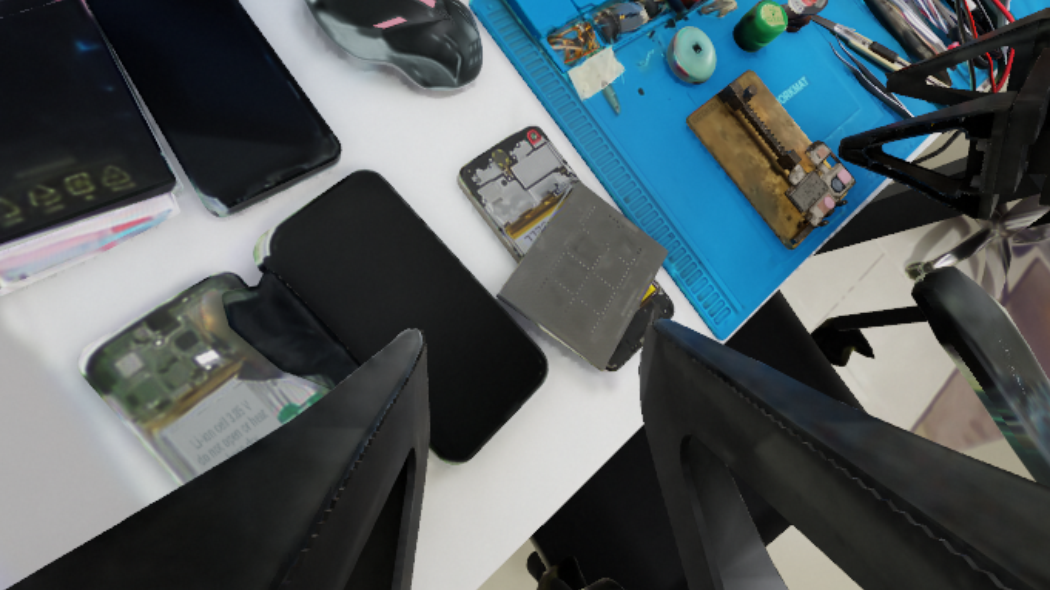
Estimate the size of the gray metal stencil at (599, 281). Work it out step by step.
Physical size ≈ 7.8 cm
Opposite edges: (536, 238), (638, 309)
Apparent size = sqrt((638 - 536)^2 + (309 - 238)^2) = 124 px
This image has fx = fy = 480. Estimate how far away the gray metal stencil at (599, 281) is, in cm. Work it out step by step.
Distance from the camera = focal length * physical size / apparent size = 480 * 7.8 / 124 = 30.2 cm
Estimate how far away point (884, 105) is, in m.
0.42
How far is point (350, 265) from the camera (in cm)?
25.7
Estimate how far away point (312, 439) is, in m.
0.04
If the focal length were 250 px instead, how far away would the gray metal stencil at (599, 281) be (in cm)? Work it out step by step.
Distance from the camera = focal length * physical size / apparent size = 250 * 7.8 / 124 = 15.7 cm
